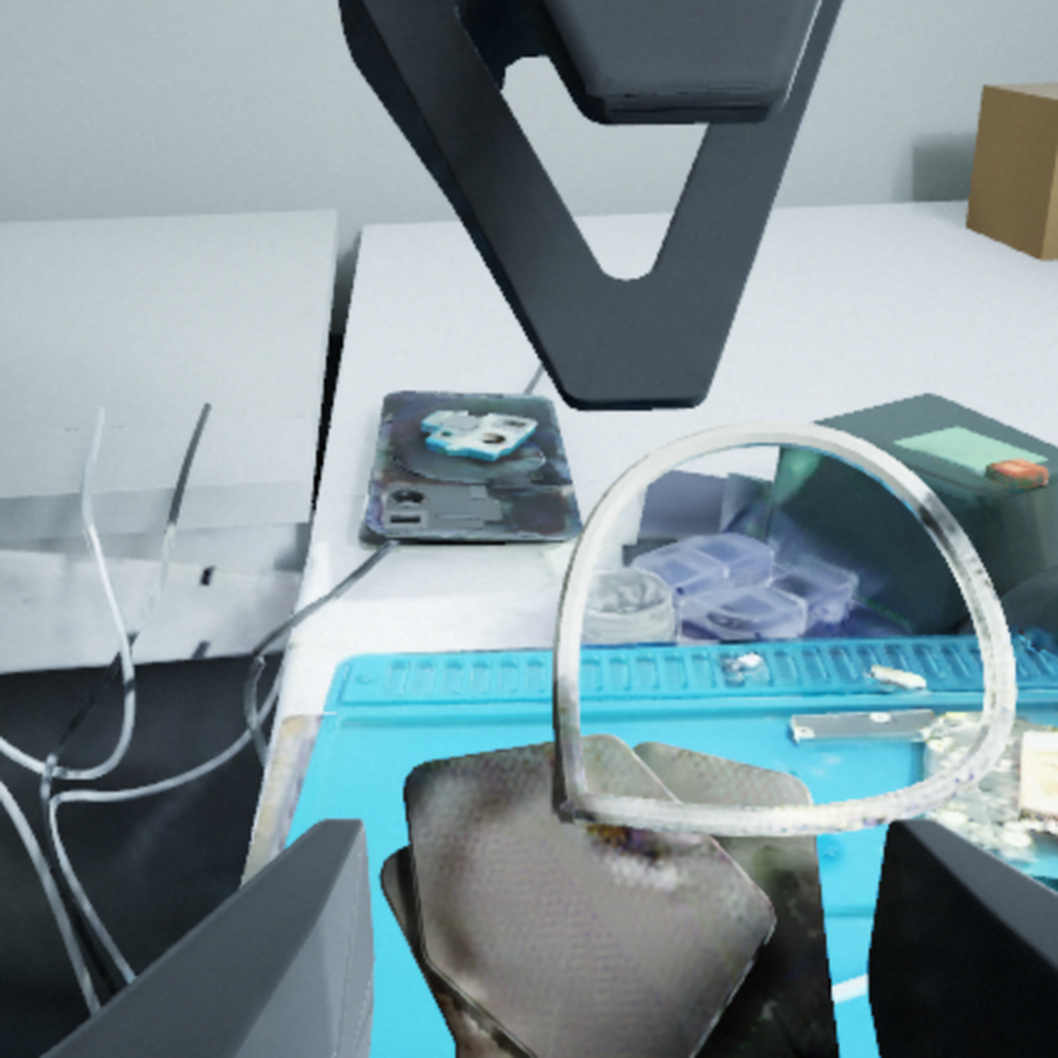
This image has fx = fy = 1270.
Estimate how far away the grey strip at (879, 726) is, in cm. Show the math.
Physical span ≈ 3.0 cm
Opposite edges: (794, 730), (936, 724)
Apparent span = sqrt((936 - 794)^2 + (730 - 724)^2) = 142 px
Distance = focal length * physical span / apparent span = 1270 * 3.0 / 142 = 26.8 cm
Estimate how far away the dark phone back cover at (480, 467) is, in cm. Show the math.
Physical span ≈ 7.6 cm
Opposite edges: (373, 464), (569, 470)
Apparent span = sqrt((569 - 373)^2 + (470 - 464)^2) = 196 px
Distance = focal length * physical span / apparent span = 1270 * 7.6 / 196 = 49.2 cm
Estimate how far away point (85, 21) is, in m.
0.93
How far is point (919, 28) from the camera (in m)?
1.01
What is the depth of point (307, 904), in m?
0.06
